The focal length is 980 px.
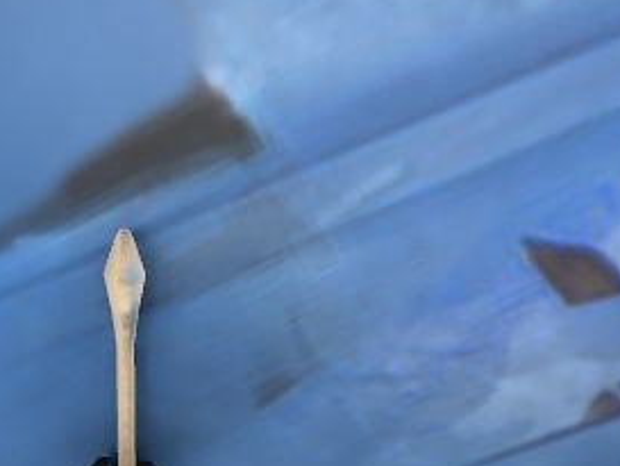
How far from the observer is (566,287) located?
13.3 cm

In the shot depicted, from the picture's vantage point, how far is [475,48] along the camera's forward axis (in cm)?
12.0

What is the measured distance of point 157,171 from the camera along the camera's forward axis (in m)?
0.118

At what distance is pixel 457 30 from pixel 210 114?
1.16 inches

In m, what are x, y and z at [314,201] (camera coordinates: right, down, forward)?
(0.000, -0.004, 0.123)

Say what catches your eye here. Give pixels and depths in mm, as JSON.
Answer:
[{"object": "cotton swab", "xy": [128, 278], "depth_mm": 117}]

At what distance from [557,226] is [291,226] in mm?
33

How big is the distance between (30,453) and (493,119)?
7.4 centimetres

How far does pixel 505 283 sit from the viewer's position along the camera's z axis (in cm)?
13.2

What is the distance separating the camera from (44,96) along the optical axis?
4.44 inches

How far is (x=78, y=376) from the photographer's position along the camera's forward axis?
0.416ft

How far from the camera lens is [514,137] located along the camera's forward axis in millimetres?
124

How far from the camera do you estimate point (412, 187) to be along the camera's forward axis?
0.125 m

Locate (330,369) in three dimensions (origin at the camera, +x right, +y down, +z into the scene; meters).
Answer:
(0.002, 0.018, 0.132)
